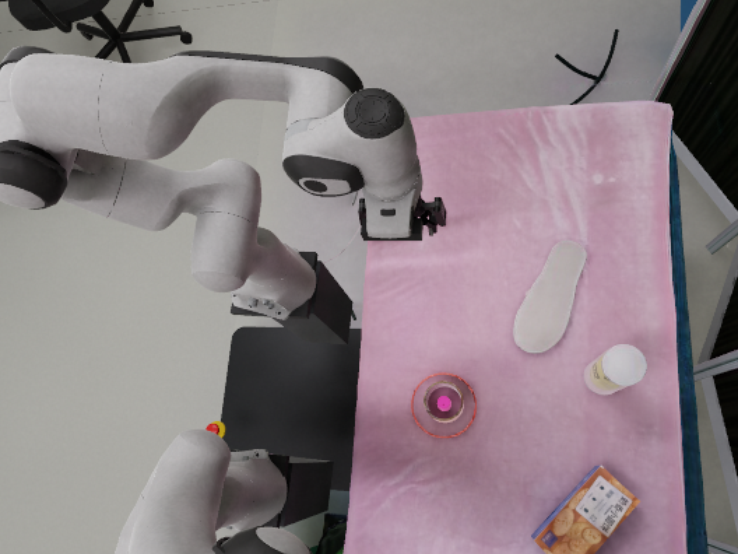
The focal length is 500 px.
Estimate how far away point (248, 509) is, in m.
0.98
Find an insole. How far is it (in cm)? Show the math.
Position in the image: (561, 270)
Endpoints: (531, 352), (568, 240)
Span in the image = sqrt((568 - 531)^2 + (352 - 240)^2) = 118 px
True span ≈ 27.9 cm
Depth = focal length * true span / span in the image = 500 * 27.9 / 118 = 118.2 cm
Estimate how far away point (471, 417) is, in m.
1.10
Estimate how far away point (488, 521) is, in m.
1.05
